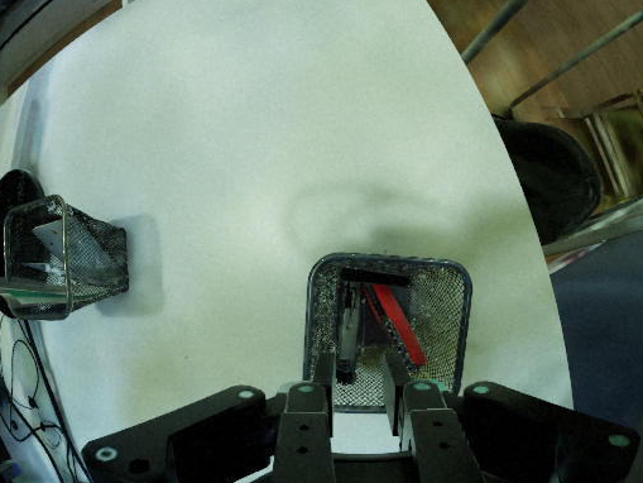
The segment joining the mesh basket @ 311,323 and the translucent plastic packet @ 12,292 has a length of 22.4 centimeters.
Depth-wise, the red pocket knife @ 389,320 exceeds the mesh basket @ 311,323 by 6.0 centimeters.
The camera sees the translucent plastic packet @ 12,292 at a depth of 16.3 centimeters.
Of the spot at 408,334 and the spot at 612,259, the camera is farther from the spot at 612,259.
The distance separating the spot at 612,259 and the spot at 236,465 is roughly 109.9 centimeters.
